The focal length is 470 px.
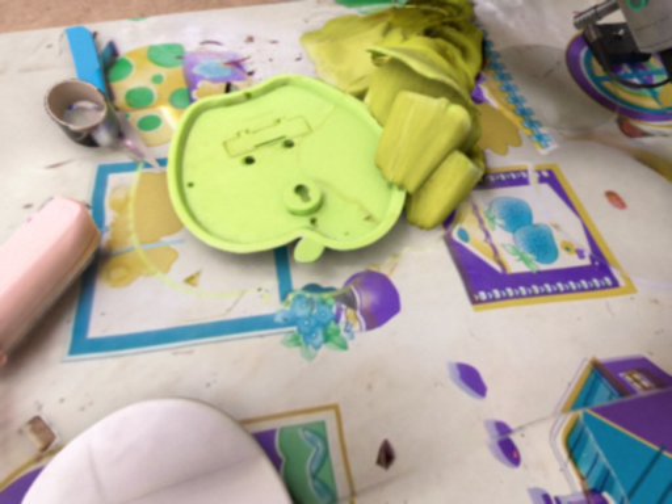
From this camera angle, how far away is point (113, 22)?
0.463 metres

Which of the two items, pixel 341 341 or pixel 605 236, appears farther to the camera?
pixel 605 236

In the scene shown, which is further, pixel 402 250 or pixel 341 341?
pixel 402 250

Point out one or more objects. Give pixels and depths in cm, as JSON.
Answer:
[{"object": "green apple shaped cover", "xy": [232, 211], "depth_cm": 31.6}, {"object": "blue handled knife", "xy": [91, 68], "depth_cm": 40.9}, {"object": "green rag", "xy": [394, 75], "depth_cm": 33.7}]

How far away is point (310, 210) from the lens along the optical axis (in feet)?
1.019

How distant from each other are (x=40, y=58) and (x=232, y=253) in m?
0.288

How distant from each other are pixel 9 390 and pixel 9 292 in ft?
0.176

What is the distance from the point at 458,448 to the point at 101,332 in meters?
0.212

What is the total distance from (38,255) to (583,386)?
319mm

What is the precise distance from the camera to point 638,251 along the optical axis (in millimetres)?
332

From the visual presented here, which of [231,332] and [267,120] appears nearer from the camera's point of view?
[231,332]

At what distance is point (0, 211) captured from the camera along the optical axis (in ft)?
1.086

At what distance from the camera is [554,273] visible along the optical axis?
311 millimetres

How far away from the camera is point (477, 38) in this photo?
0.455 meters

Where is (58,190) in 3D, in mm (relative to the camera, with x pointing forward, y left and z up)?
(345, 202, 44)

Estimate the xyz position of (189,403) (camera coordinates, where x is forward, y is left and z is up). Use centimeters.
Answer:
(23.4, 7.2, -7.5)

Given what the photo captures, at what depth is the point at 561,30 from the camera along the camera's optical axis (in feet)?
1.586

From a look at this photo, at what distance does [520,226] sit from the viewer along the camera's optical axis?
333 mm
